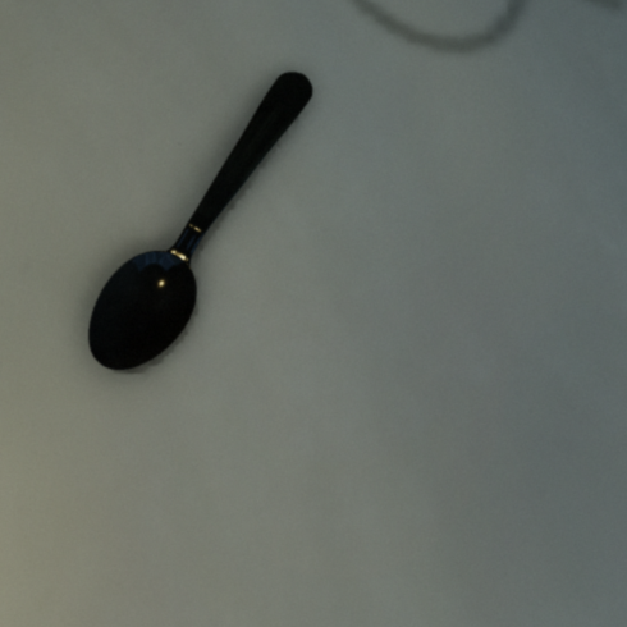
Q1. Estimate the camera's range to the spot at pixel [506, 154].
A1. 688 millimeters

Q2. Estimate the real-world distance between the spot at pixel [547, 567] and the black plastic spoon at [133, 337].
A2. 194 millimeters

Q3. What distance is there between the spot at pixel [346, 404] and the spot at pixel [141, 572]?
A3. 108 millimeters

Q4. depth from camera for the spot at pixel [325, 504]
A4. 641 millimeters

